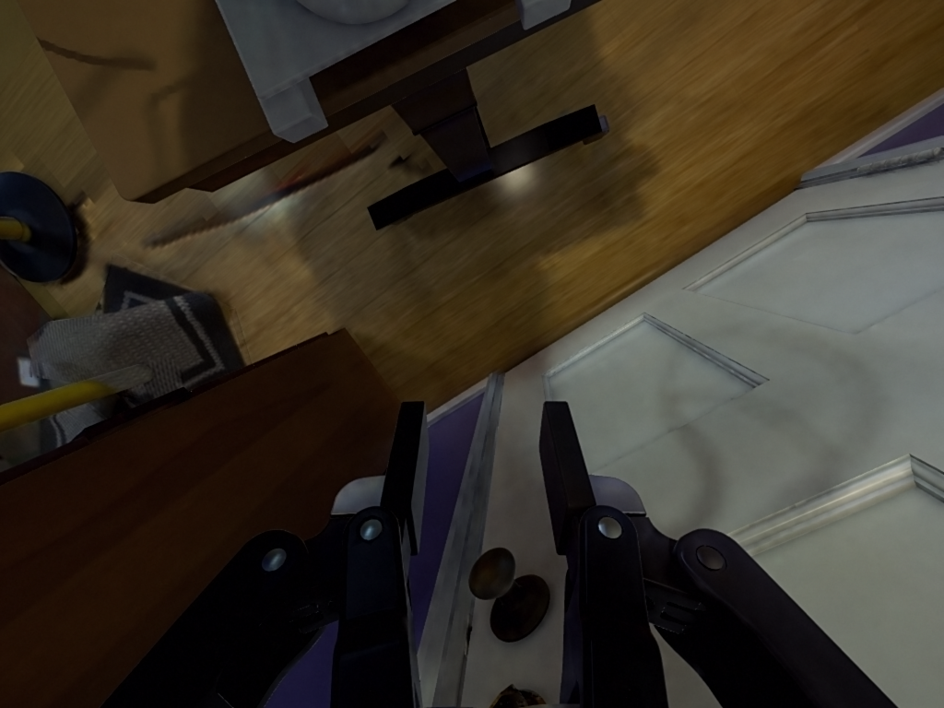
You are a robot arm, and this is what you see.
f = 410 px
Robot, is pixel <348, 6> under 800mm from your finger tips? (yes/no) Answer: Yes
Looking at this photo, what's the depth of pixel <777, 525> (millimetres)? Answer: Relative to the camera, pixel <777, 525> sits at a depth of 322mm.
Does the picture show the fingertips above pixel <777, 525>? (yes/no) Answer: Yes.
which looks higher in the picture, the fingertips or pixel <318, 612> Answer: The fingertips are higher in the picture.
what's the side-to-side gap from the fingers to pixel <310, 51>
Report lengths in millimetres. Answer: Relative to the jaws, the side-to-side position of pixel <310, 51> is 129mm to the left.
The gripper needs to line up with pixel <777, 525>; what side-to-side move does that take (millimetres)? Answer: With respect to the gripper tips, the lateral displacement of pixel <777, 525> is 237mm to the right.
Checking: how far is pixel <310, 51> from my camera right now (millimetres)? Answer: The distance between the lens and pixel <310, 51> is 315mm.
